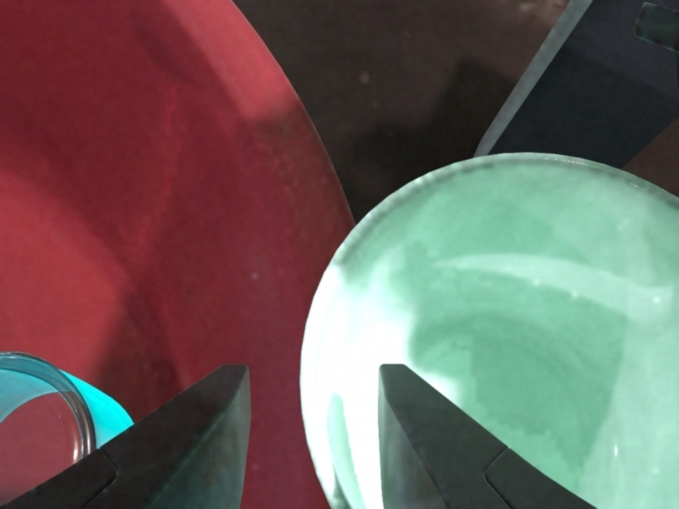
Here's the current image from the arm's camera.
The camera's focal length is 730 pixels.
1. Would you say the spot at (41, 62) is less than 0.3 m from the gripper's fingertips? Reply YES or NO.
YES.
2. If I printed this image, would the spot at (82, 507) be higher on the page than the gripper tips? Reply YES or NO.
NO.
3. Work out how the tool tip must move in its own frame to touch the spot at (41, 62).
Left 0.104 m / up 0.039 m / forward 0.168 m.
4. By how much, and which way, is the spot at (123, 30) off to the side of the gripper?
Left 0.062 m.
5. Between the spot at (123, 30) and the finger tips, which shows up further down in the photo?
The finger tips.
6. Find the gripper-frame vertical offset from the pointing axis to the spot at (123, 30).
Up 0.052 m.
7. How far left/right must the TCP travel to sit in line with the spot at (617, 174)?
Right 0.054 m.
